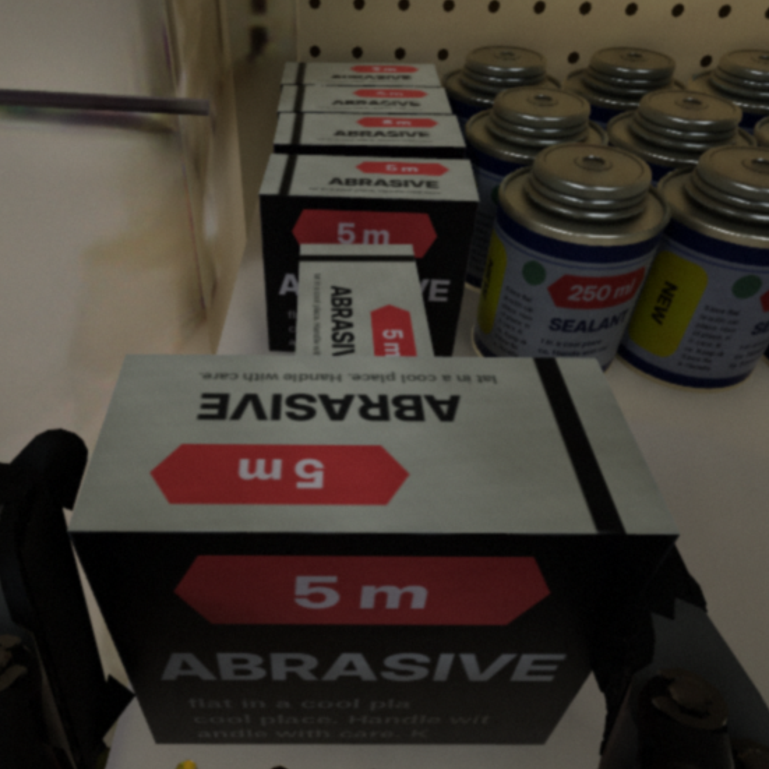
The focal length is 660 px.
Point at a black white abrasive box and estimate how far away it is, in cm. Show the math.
Position in the image: (284, 539)
Endpoints: (74, 548), (668, 552)
Size in pixels = √((668 − 74)² + (552 − 548)²) = 594 px
Actual size ≈ 8.8 cm
Depth = focal length × actual size ÷ size in pixels = 660 × 8.8 ÷ 594 = 9.8 cm
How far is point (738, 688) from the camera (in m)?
0.09
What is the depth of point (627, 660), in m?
0.10
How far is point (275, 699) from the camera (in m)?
0.13
